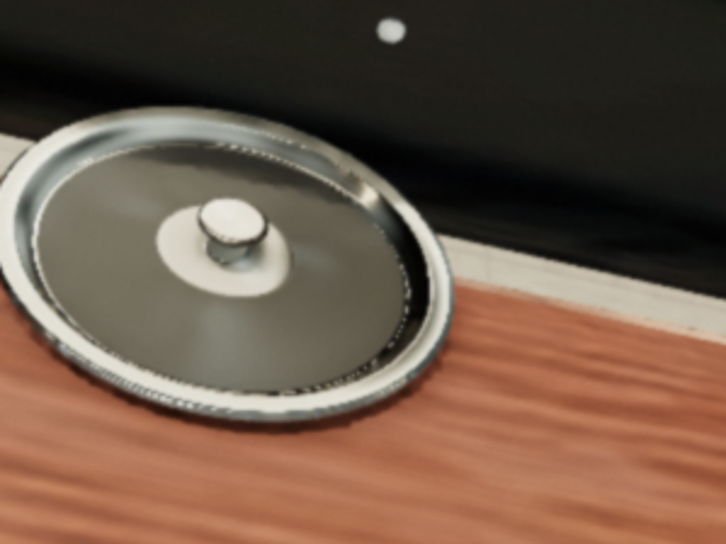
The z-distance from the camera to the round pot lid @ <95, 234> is 0.36 m.
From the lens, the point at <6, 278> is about 0.33 m away.
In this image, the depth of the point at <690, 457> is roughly 0.35 m.
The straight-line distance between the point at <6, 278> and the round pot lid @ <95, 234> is 0.03 m.
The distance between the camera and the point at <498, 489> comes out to 0.33 m.
